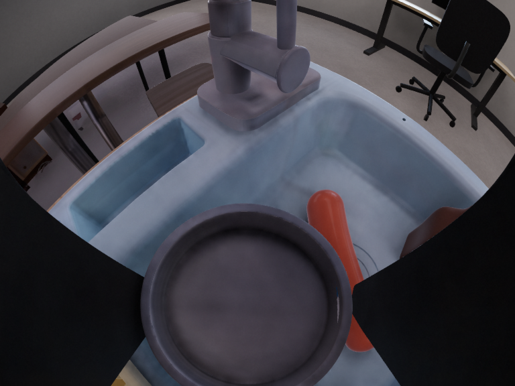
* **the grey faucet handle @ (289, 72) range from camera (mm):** 92
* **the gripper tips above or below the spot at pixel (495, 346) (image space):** above
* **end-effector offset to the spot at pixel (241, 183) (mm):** left: 9, up: 38 and forward: 65
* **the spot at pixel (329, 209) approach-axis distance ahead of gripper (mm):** 64
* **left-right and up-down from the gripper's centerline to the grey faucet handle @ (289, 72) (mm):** right: 15 and up: 93
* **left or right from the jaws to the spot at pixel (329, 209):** right
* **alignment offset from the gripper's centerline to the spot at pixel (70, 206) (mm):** left: 115 and up: 28
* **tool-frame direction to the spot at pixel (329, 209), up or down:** up
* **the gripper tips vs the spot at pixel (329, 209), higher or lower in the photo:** lower
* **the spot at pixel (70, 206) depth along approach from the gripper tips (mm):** 32
